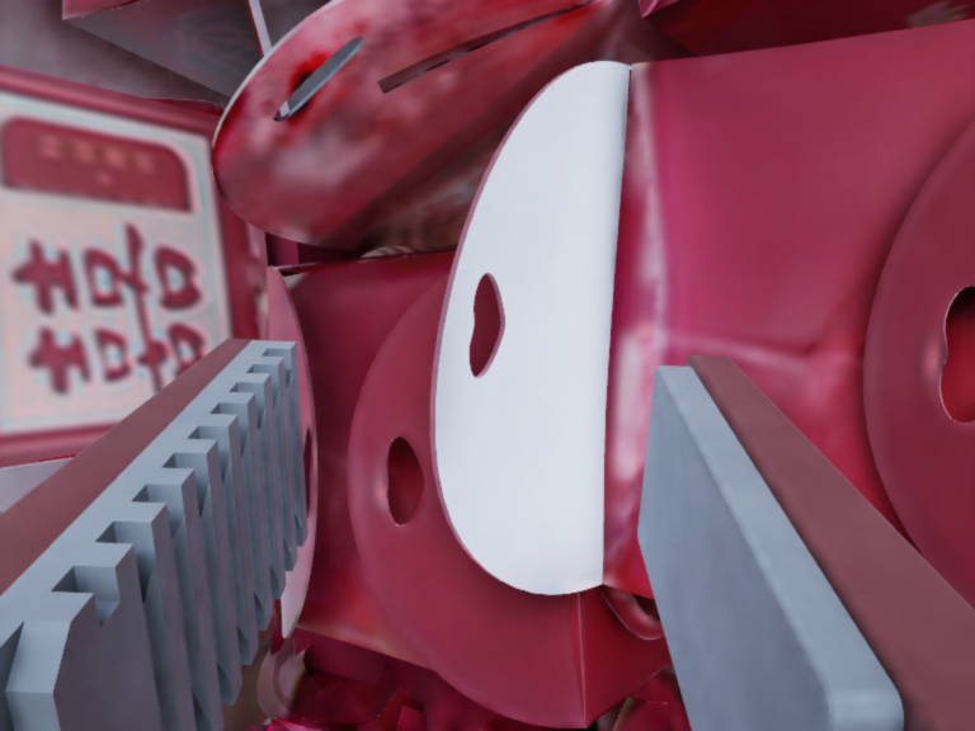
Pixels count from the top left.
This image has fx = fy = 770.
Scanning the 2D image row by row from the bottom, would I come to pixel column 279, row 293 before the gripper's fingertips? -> no
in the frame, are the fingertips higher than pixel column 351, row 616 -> yes
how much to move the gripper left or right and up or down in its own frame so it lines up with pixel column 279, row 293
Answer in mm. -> 49 to the left, then 14 down
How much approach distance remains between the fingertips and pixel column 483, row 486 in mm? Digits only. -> 31
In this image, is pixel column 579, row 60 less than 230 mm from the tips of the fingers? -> yes
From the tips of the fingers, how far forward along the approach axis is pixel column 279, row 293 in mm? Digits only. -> 107
